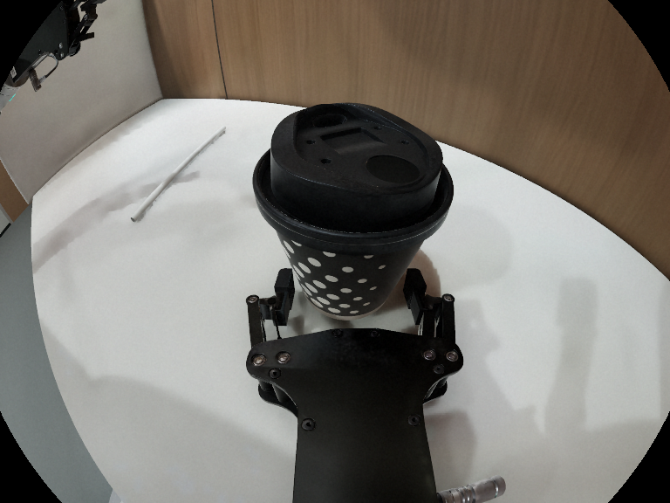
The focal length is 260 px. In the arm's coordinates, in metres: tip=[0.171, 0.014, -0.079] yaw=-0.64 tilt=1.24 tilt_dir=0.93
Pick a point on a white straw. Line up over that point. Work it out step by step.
White straw: at (164, 185)
Spot straight below the gripper: (349, 290)
Offset right in the picture ≈ -0.212 m
Offset up in the picture ≈ 0.135 m
Picture right, in the arm's axes = (cos(yaw), sin(yaw)) = (cos(-0.64), sin(-0.64)) = (0.802, -0.597)
Picture up, in the arm's axes = (-sin(yaw), cos(yaw)) = (0.597, 0.802)
Move = offset right × picture right + offset up × picture up = -0.212 × (0.802, -0.597) + 0.135 × (0.597, 0.802) = (-0.089, 0.235) m
New position = tip + move = (0.171, 0.014) + (-0.089, 0.235) = (0.082, 0.249) m
Distance to move = √((-0.089)² + 0.235²) = 0.251 m
Lined up before moving (within 0.02 m)? 0.251 ≥ 0.02, so no
